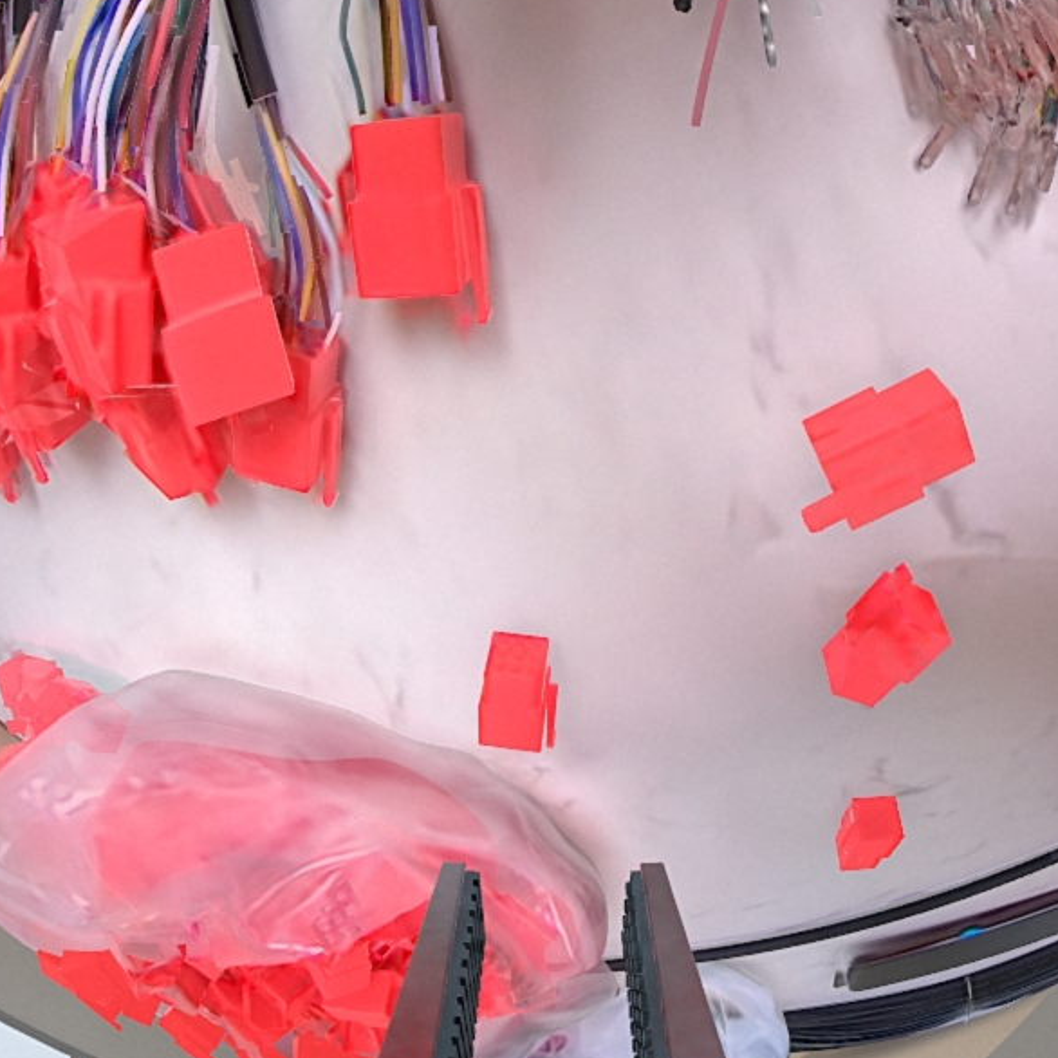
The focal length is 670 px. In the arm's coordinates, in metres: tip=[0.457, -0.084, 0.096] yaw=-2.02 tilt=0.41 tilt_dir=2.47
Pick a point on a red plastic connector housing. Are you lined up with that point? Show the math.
Red plastic connector housing: at (867, 452)
Where the gripper would land: (577, 676)
Gap right in the image: about 0.052 m
Gap up in the image: about 0.084 m
Image right, in the arm's axes = (cos(yaw), sin(yaw)) = (cos(-2.02), sin(-2.02)) = (-0.434, -0.901)
Image up, in the arm's axes = (-sin(yaw), cos(yaw)) = (0.901, -0.434)
Move = gap right * image right + gap up * image up = 0.052 * (-0.434, -0.901) + 0.084 * (0.901, -0.434) = (0.053, -0.083) m
Goal = tip + move = (0.457, -0.084) + (0.053, -0.083) = (0.510, -0.167) m
Distance to move = sqrt(0.053^2 + (-0.083)^2) = 0.098 m
Lined up (within 0.02 m)? 0.098 >= 0.02, so no
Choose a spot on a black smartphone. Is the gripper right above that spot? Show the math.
Black smartphone: at (932, 943)
Where the gripper would land: (577, 676)
Gap right in the image: about 0.206 m
Gap up in the image: about -0.219 m
Image right, in the arm's axes = (cos(yaw), sin(yaw)) = (cos(-2.02), sin(-2.02)) = (-0.434, -0.901)
Image up, in the arm's axes = (-sin(yaw), cos(yaw)) = (0.901, -0.434)
Move = gap right * image right + gap up * image up = 0.206 * (-0.434, -0.901) + (-0.219) * (0.901, -0.434) = (-0.287, -0.091) m
Goal = tip + move = (0.457, -0.084) + (-0.287, -0.091) = (0.170, -0.175) m
Distance to move = sqrt((-0.287)^2 + (-0.091)^2) = 0.301 m
Lined up (within 0.02 m)? 0.301 >= 0.02, so no
